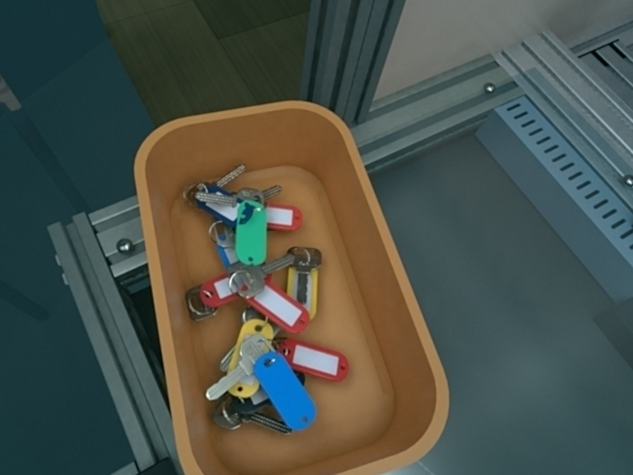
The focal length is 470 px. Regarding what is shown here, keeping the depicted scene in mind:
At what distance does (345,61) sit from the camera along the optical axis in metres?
0.35

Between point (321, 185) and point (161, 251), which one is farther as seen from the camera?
point (321, 185)

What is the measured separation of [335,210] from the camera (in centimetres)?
37.4

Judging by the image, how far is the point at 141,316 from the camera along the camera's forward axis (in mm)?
388

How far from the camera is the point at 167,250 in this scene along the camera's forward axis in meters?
0.31

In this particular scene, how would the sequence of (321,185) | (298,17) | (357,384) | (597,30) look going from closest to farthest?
(357,384)
(321,185)
(597,30)
(298,17)

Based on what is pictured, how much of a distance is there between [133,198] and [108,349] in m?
0.12

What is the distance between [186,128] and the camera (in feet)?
1.06

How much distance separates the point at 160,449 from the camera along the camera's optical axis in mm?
312

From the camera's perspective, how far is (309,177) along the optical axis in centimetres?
39.5

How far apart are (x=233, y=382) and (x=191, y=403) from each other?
28 mm

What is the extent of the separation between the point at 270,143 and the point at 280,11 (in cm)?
139.0

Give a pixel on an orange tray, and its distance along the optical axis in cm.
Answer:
(252, 371), 29.5 cm

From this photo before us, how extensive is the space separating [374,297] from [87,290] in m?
0.21

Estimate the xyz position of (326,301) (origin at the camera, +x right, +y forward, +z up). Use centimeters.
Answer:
(0.7, 35.5, -4.8)

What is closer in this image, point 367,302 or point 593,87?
point 367,302

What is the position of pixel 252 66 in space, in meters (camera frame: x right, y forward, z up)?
(-0.200, 1.454, 0.537)

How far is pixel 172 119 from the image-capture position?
1336 millimetres
